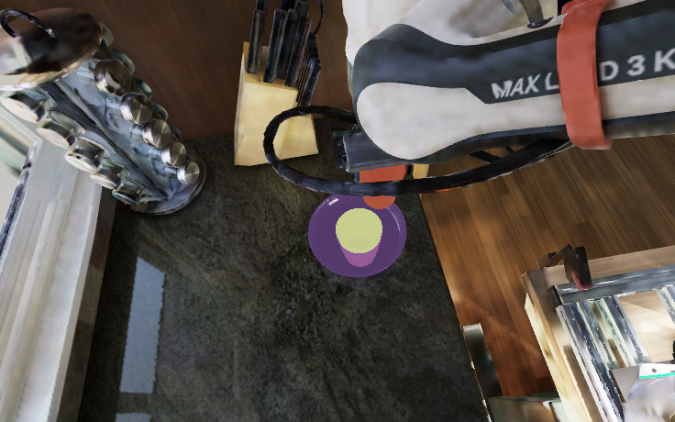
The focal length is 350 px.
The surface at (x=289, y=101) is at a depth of 25.2 inches.
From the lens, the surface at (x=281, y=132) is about 27.8 inches away.
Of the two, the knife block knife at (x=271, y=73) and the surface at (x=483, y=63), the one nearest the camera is the surface at (x=483, y=63).
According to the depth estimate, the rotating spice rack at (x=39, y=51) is 18.9 inches from the camera.
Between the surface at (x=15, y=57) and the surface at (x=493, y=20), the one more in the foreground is the surface at (x=493, y=20).
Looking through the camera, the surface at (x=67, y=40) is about 19.3 inches away.
